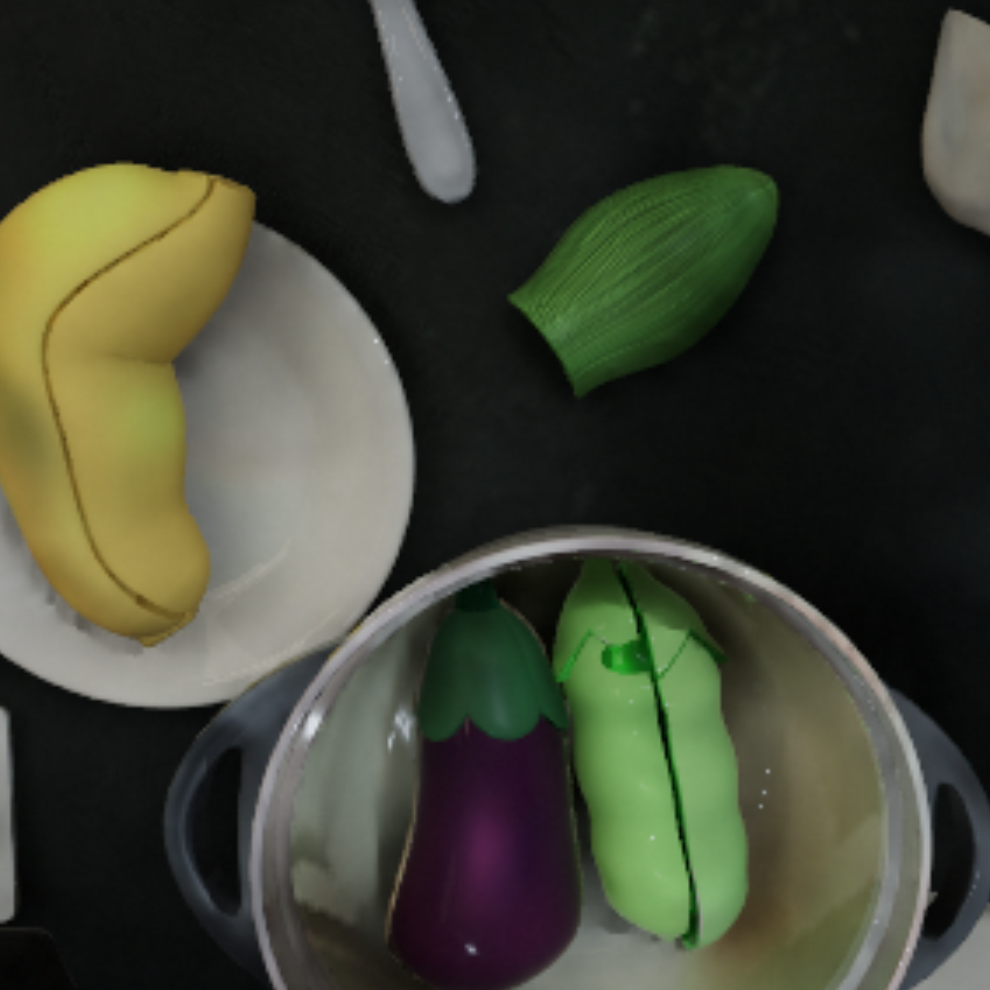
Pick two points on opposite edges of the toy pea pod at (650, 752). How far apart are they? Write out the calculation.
Actual size: about 3.1 cm
Edge pixels: (574, 761), (730, 744)
Apparent size = sqrt((730 - 574)^2 + (761 - 744)^2) = 157 px
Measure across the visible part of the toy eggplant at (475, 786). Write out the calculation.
Actual size: about 3.2 cm
Edge pixels: (413, 779), (573, 799)
Apparent size = sqrt((573 - 413)^2 + (799 - 779)^2) = 161 px
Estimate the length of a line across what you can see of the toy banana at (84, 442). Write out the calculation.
Actual size: about 7.8 cm
Edge pixels: (65, 601), (119, 164)
Apparent size = sqrt((119 - 65)^2 + (601 - 164)^2) = 440 px
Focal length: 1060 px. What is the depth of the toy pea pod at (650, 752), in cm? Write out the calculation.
Distance from the camera = focal length * actual size / apparent size = 1060 * 3.1 / 157 = 20.9 cm
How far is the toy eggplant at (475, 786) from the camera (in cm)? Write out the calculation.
Distance from the camera = focal length * actual size / apparent size = 1060 * 3.2 / 161 = 21.1 cm
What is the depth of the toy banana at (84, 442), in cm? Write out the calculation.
Distance from the camera = focal length * actual size / apparent size = 1060 * 7.8 / 440 = 18.8 cm
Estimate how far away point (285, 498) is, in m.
0.22
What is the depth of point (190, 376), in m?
0.22
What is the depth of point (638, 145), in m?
0.22
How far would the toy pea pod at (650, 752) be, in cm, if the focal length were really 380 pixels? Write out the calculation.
Distance from the camera = focal length * actual size / apparent size = 380 * 3.1 / 157 = 7.5 cm
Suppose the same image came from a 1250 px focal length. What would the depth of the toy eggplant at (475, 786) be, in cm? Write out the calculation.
Distance from the camera = focal length * actual size / apparent size = 1250 * 3.2 / 161 = 24.8 cm
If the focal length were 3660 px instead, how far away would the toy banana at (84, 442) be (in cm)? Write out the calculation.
Distance from the camera = focal length * actual size / apparent size = 3660 * 7.8 / 440 = 64.9 cm
